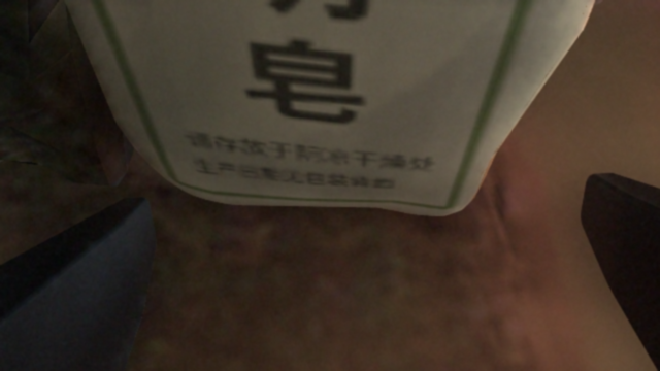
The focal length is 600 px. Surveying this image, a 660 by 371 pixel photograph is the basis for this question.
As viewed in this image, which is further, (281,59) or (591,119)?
(591,119)

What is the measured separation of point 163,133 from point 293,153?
0.024 meters

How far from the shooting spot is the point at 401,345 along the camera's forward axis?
117mm

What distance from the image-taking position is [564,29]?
0.076m

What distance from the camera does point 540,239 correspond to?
0.421ft

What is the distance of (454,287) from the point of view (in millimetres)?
123

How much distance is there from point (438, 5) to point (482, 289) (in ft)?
0.222

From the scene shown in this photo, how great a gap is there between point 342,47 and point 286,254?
0.187 feet

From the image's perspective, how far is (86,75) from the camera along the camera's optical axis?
0.358ft

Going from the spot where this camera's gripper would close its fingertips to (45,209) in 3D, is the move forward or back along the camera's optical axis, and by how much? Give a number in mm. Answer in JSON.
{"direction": "forward", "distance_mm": 19}

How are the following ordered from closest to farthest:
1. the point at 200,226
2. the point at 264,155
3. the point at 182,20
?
the point at 182,20
the point at 264,155
the point at 200,226

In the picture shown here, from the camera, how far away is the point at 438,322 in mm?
119

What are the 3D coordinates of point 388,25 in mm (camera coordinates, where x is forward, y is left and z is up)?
(78, -8, 21)

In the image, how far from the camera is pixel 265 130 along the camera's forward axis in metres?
0.102

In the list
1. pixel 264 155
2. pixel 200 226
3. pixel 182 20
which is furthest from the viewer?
pixel 200 226

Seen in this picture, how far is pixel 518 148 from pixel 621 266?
4.6cm

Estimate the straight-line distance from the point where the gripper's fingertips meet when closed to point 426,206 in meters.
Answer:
0.014

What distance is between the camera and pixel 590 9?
75mm

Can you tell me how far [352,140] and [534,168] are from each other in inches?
2.25

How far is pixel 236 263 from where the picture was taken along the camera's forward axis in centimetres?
12.6

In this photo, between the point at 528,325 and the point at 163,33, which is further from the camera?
the point at 528,325

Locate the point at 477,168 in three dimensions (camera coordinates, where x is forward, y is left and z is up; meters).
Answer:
(0.108, -0.027, 0.003)

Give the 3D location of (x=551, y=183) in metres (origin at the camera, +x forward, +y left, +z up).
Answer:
(0.136, -0.050, 0.000)

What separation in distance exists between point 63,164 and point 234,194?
0.033 m

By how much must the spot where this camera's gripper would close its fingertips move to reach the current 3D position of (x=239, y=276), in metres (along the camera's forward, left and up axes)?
(0.011, 0.026, -0.014)

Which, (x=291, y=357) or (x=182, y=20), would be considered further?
(x=291, y=357)

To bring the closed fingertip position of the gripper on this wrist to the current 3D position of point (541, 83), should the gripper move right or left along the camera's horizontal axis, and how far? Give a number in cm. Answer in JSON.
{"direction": "right", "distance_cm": 2.3}
